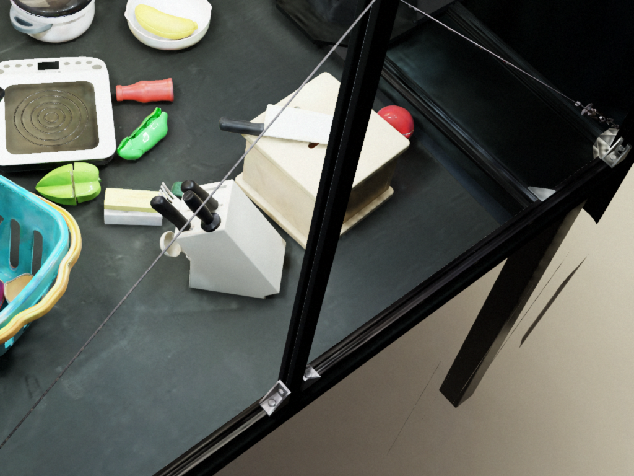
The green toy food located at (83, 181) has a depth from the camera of 1.29m.
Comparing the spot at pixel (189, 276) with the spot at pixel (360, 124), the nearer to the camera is the spot at pixel (360, 124).
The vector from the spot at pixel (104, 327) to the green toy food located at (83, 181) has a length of 0.19m.
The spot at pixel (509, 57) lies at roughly 1.53m from the camera.
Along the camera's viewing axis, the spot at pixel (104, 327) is 1.23m out.
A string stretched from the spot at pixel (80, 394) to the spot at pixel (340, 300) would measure 0.33m.
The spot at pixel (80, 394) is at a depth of 1.18m.
